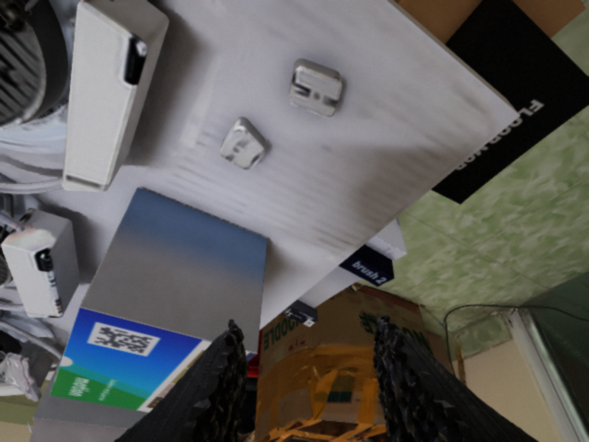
Relative to my fingers, the spot at (128,355) is on my left.
The small grey block at (321,94) sits 0.097 m from the gripper's fingertips.
To line the gripper up with the spot at (465,133), it should move 0.075 m right and 0.030 m up.
The spot at (338,180) lies roughly 0.110 m from the fingertips.
Ignoring sideways offset, the spot at (128,355) is ahead of the fingertips along the gripper's axis by 0.055 m.
For the arm to point straight at the spot at (128,355), its up/down shift in the gripper's own frame is 0.065 m down.
